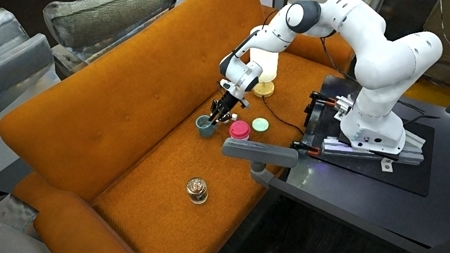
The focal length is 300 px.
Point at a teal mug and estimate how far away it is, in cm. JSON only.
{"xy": [203, 125], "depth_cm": 159.2}
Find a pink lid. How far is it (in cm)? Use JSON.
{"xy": [242, 128], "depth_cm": 135.6}
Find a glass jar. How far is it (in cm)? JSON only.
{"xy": [194, 188], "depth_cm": 128.5}
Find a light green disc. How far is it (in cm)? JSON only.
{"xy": [256, 125], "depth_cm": 156.9}
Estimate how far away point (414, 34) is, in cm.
86.9
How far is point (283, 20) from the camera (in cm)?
109.0
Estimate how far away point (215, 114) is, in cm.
149.0
